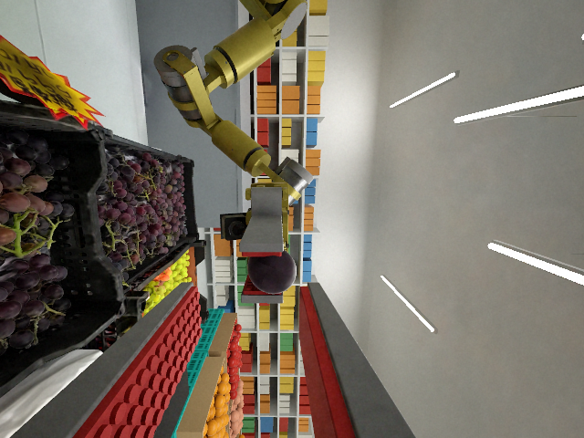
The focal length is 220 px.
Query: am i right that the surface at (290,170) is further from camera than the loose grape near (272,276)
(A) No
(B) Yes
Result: (B) Yes
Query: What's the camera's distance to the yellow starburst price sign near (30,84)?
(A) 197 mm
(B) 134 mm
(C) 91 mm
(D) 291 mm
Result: (D) 291 mm
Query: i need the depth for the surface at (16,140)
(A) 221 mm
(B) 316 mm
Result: (B) 316 mm
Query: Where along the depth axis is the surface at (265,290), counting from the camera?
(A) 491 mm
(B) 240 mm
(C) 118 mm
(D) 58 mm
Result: (C) 118 mm
